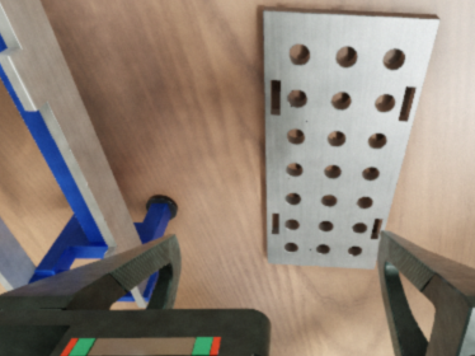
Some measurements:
Can you confirm the jaws are lined up with the plate at <393, 79> to within 0.043 meters? True or false?
false
How far must the end effector move forward until its tips are level with the plate at <393, 79>? Answer in a sentence.
Along the tool axis, the plate at <393, 79> sits beyond the tool tip by 0.063 meters.
